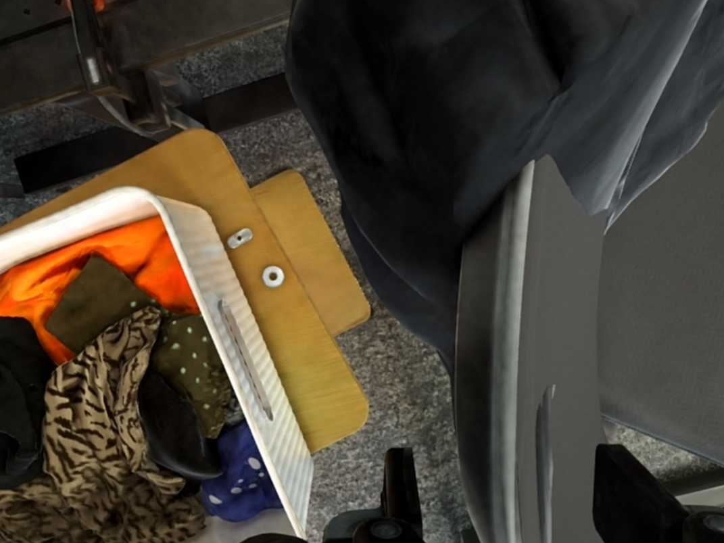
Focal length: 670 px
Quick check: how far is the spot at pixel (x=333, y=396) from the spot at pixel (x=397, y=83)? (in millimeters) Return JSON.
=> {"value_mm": 512}
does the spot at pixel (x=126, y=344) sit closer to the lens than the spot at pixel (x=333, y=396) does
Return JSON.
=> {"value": true}
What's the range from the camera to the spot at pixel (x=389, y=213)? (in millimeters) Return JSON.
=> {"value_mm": 153}
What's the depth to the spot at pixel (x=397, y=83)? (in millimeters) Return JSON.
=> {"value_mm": 130}
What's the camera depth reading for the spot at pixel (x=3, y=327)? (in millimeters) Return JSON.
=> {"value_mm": 536}
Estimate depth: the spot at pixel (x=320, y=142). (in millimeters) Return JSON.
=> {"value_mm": 169}
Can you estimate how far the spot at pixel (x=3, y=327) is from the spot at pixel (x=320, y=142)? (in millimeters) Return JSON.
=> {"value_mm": 465}
